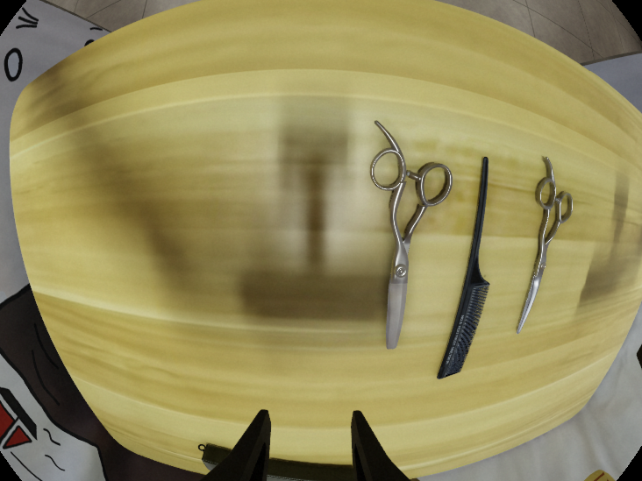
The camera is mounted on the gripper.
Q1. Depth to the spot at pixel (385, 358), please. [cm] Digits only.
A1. 20

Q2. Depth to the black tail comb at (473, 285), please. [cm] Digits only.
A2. 18

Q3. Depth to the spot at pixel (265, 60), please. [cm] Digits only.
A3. 14

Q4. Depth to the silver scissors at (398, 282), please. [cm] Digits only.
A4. 18

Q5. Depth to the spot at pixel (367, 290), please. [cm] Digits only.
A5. 18

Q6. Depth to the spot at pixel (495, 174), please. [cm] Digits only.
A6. 16

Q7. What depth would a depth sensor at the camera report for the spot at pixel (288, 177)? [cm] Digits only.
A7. 16

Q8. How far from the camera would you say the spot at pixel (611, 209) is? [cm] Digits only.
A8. 17

